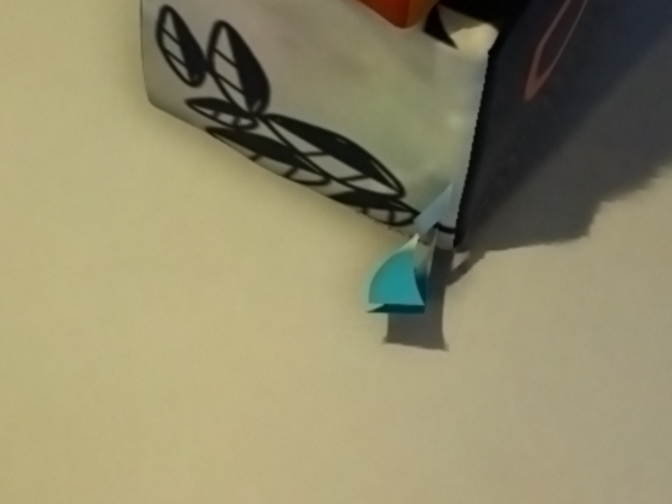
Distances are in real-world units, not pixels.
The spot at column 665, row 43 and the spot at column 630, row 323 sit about 0.068 metres from each other.
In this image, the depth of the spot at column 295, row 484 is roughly 0.684 metres.
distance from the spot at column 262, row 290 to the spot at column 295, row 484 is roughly 0.044 metres
